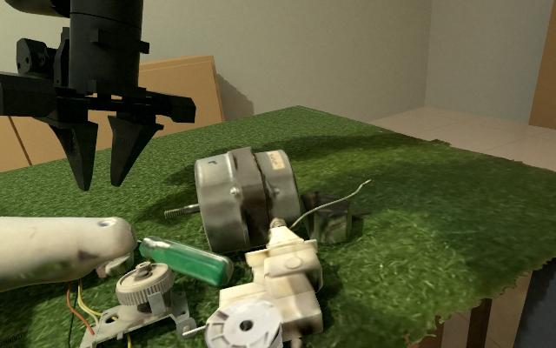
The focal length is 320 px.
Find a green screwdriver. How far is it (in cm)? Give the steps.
Pixel: (159, 250)
Endpoints: (179, 272), (189, 244)
Span in the image = √((189 − 179)² + (272 − 244)²) = 30 px
Actual span ≈ 2.3 cm
Depth = focal length × actual span / span in the image = 320 × 2.3 / 30 = 24.5 cm
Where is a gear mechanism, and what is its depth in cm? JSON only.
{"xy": [138, 309], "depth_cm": 22.4}
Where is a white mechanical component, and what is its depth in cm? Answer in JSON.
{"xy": [294, 304], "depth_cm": 20.4}
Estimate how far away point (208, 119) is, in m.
1.938
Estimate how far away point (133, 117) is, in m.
0.328
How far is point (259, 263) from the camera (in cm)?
22.5
